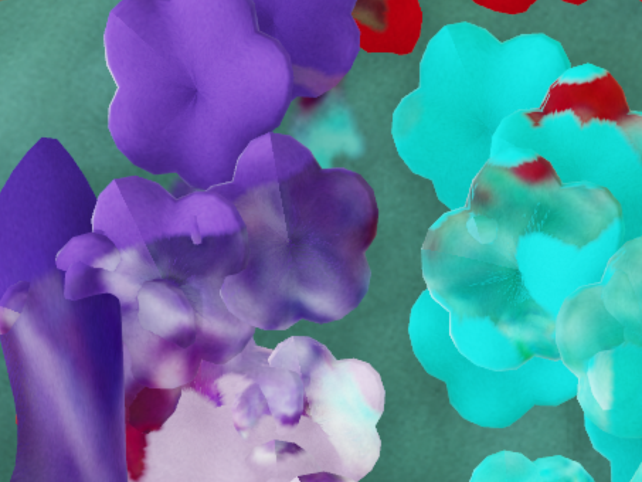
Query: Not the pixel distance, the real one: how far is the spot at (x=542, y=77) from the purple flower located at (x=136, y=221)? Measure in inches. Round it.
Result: 3 in
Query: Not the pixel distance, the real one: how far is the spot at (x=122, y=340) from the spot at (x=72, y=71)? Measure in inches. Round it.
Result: 3 in
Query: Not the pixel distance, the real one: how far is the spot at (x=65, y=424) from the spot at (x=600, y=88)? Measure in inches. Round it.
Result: 5 in
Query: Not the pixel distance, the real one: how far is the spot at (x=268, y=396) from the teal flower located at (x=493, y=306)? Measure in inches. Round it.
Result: 2 in
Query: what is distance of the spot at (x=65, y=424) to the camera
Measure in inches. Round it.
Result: 25 in
